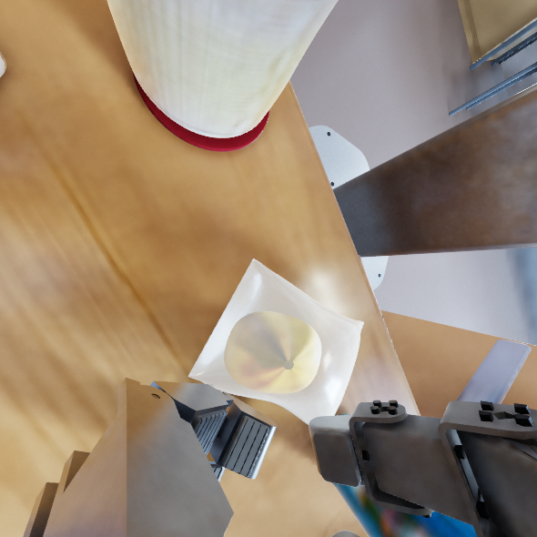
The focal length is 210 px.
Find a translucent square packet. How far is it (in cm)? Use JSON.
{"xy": [309, 345], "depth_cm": 11.1}
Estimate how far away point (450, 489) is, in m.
0.072
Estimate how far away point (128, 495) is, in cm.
3.2
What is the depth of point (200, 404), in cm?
8.0
